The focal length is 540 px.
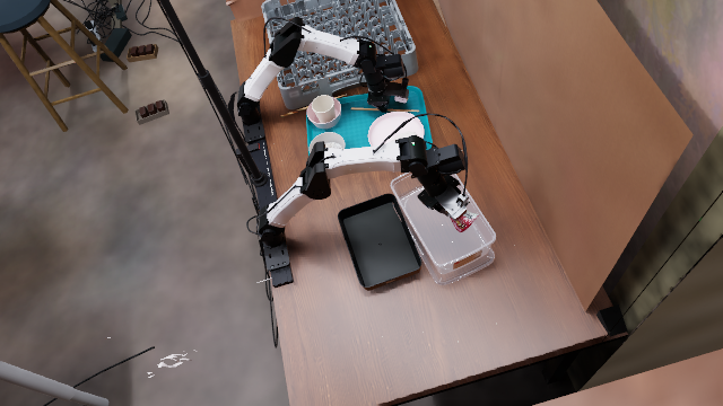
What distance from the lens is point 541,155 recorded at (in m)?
1.39

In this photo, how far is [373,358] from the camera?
143.9cm

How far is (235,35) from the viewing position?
2.18 m

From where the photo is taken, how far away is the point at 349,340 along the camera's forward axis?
1.47 m

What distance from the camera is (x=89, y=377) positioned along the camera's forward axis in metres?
2.33

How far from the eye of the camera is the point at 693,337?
1.64m

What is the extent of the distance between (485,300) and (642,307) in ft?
1.26

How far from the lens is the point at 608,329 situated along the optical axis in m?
1.37

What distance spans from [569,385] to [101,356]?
197.0cm

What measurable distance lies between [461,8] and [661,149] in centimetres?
105.3

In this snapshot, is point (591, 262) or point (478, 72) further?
point (478, 72)

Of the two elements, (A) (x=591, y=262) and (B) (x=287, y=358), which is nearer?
(A) (x=591, y=262)

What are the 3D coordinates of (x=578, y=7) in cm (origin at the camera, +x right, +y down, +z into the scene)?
(39.9, -35.9, 98.5)

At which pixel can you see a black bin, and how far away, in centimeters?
[365,226], 164.0 centimeters

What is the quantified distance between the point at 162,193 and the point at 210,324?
0.81m

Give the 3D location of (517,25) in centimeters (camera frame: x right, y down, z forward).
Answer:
(37.8, -43.0, 129.8)

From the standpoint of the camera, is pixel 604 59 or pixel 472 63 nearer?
pixel 604 59

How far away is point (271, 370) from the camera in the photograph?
87.77 inches
